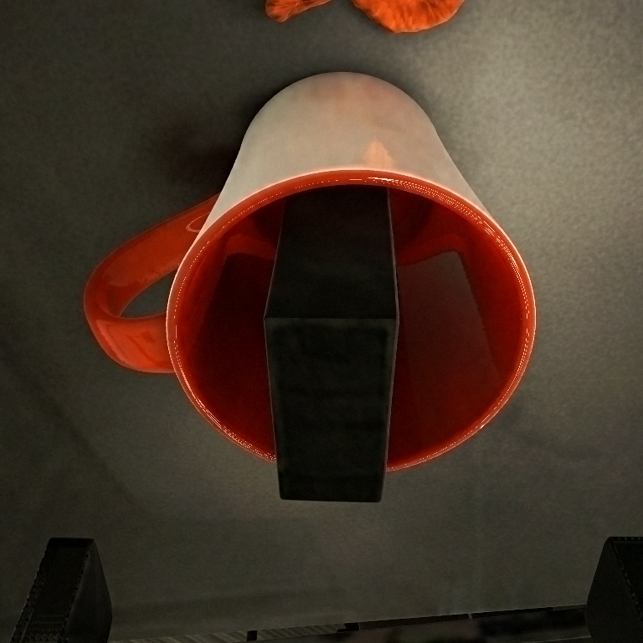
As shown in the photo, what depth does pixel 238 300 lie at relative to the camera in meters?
0.235

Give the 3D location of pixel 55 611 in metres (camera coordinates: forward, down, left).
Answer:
(0.109, 0.042, 0.038)

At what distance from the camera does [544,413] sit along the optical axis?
342mm

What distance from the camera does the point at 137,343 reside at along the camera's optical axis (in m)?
0.207

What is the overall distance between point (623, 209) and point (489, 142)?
0.060 meters

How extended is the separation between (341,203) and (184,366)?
5.8 cm

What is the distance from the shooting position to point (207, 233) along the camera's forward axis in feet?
0.558

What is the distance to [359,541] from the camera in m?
0.389

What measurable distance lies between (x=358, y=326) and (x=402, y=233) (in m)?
0.137

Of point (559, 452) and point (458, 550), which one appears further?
point (458, 550)

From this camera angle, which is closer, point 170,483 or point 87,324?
point 87,324

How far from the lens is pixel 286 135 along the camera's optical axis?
20.2 cm

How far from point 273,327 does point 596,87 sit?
17.3 centimetres

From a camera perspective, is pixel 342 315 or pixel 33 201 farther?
pixel 33 201

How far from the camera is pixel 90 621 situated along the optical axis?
0.393 ft

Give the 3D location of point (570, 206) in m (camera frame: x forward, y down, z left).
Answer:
(0.287, -0.044, -0.094)

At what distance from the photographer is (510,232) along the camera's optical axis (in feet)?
0.961
